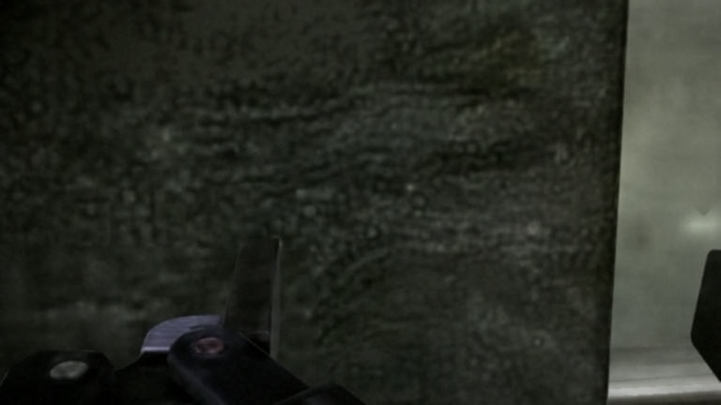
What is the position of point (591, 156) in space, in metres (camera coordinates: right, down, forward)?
(0.070, -0.014, 0.242)

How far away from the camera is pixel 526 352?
0.25 metres

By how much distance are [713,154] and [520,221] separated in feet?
0.68

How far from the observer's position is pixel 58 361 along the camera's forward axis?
0.361 ft

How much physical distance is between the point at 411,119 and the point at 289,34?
1.67 inches

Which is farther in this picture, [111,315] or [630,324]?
[630,324]

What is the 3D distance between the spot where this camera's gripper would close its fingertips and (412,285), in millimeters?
72

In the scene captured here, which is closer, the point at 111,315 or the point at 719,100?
the point at 111,315

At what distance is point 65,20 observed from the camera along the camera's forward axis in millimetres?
217

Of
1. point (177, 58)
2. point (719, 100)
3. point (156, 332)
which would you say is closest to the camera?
point (156, 332)

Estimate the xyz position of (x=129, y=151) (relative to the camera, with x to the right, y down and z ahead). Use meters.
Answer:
(-0.065, -0.014, 0.226)

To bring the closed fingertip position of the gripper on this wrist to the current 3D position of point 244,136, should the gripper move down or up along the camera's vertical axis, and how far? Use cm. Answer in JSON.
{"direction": "up", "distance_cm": 3.1}

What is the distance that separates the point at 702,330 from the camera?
0.522ft

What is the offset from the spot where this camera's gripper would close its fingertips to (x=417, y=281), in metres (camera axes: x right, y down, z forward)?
(-0.009, 0.012, 0.071)

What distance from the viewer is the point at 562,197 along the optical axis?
243 millimetres

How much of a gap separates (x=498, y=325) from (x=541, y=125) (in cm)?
6.3

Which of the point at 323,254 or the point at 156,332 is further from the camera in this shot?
the point at 323,254

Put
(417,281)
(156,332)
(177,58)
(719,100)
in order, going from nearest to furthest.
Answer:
1. (156,332)
2. (177,58)
3. (417,281)
4. (719,100)

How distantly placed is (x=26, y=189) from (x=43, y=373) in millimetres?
131

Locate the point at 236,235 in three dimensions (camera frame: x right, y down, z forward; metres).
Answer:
(-0.036, 0.010, 0.234)

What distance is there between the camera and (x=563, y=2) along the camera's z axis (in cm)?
23.2

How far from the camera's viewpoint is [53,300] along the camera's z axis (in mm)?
231

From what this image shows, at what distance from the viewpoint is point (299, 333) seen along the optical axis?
24.2cm

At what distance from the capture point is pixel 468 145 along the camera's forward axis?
23.7 centimetres

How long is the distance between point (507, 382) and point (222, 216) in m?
0.10

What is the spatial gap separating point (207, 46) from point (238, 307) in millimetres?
114

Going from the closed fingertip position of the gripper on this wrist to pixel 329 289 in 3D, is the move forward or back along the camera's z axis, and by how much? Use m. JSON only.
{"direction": "forward", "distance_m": 0.068}
